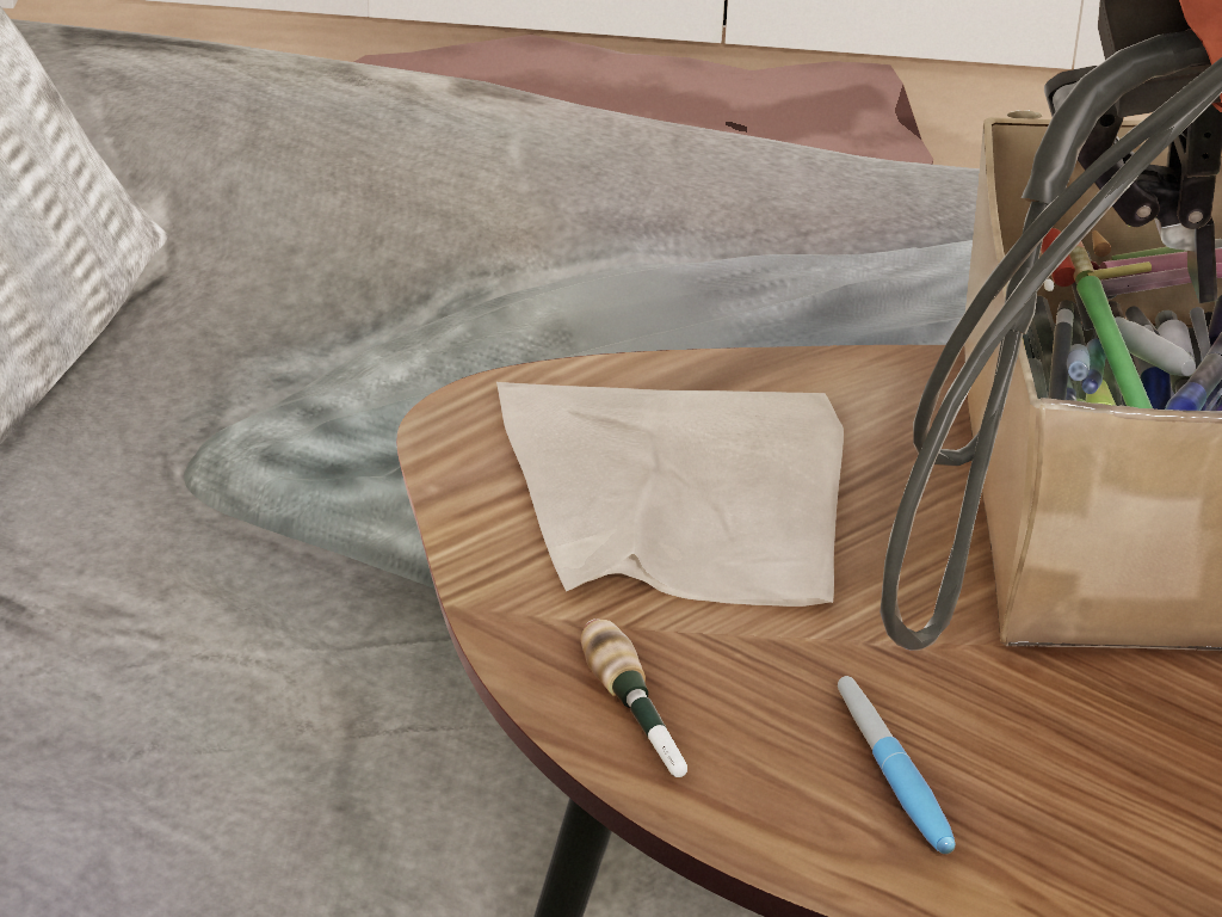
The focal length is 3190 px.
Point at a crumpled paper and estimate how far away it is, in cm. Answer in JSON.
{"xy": [763, 534], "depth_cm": 125.6}
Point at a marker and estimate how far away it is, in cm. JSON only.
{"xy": [863, 705], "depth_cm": 116.4}
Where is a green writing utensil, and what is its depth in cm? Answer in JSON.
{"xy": [1086, 289], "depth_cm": 131.4}
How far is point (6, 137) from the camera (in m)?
2.041
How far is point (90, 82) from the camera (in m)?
2.405
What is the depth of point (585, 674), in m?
1.190
